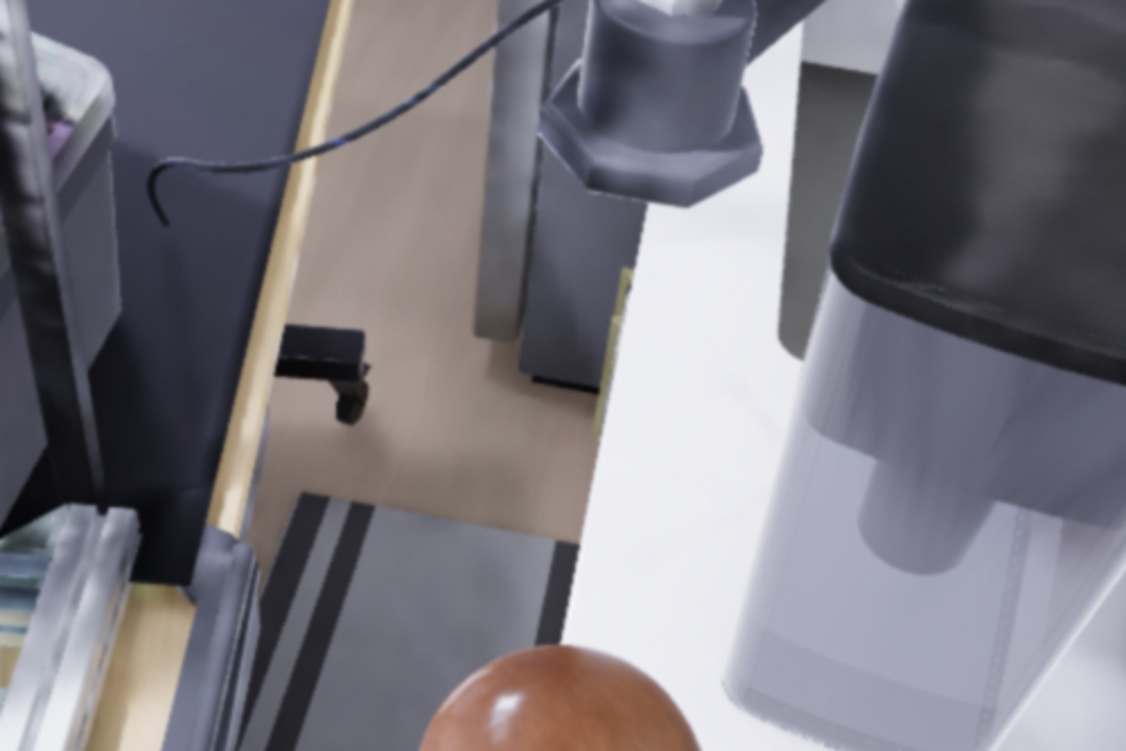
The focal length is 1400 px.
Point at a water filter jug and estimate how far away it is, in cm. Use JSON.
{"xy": [1007, 465], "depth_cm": 46.3}
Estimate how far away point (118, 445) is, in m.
0.923
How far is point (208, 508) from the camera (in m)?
0.896
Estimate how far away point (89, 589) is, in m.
0.814
